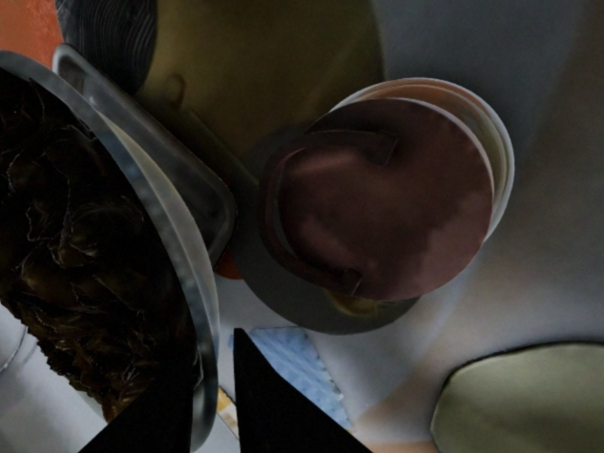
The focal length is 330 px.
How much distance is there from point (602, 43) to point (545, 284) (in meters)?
0.13

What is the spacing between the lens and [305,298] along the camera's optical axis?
1.055 ft

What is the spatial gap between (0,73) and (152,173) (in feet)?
0.20

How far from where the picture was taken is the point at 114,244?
7.2cm

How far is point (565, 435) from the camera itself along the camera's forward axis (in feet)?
0.83

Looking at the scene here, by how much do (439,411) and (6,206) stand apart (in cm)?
32.9

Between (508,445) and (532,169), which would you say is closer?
(532,169)

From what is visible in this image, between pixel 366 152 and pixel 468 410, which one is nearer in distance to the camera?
pixel 366 152

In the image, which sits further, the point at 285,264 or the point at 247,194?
the point at 247,194

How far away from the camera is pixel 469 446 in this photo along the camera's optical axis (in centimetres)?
28.6

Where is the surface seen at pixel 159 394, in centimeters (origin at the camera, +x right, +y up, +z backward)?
(-3.2, -3.8, -6.4)

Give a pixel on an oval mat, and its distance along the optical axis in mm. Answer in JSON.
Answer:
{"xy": [571, 425], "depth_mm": 248}

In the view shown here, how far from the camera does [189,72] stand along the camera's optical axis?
29.8cm

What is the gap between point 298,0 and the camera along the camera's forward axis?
24.3cm

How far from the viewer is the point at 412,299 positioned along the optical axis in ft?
0.90

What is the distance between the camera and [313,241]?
17.6 cm

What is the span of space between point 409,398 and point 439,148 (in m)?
0.25

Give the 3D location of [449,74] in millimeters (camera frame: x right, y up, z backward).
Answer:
(78, 84, -223)
